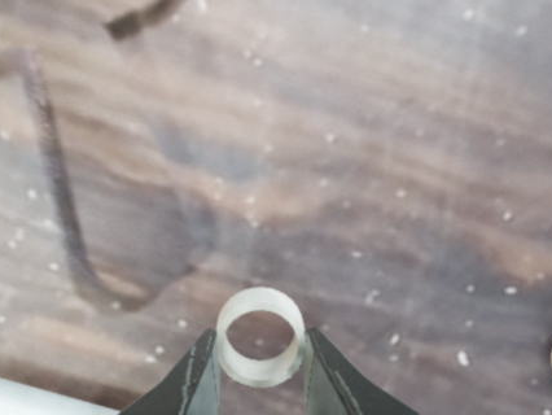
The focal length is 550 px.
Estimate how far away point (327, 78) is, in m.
0.16
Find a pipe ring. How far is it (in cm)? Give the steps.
Position in the image: (239, 363)
Opposite edges: (261, 287), (261, 387)
Span in the image = 387 - 287 = 100 px
Actual span ≈ 2.3 cm
Depth = focal length * actual span / span in the image = 550 * 2.3 / 100 = 12.7 cm
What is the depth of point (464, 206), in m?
0.17
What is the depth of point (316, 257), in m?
0.17
